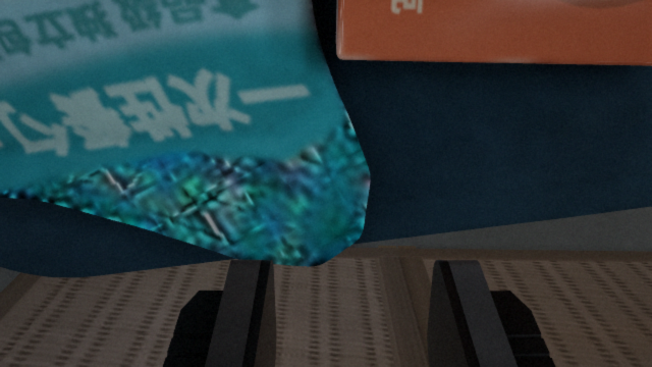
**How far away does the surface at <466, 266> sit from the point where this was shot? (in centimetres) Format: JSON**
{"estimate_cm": 11}

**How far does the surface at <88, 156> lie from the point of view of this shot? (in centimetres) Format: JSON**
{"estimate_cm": 17}

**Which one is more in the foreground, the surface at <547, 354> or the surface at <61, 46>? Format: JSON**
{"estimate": "surface at <547, 354>"}

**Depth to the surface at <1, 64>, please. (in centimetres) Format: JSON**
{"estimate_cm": 15}

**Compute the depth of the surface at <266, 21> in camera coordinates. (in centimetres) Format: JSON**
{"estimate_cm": 15}

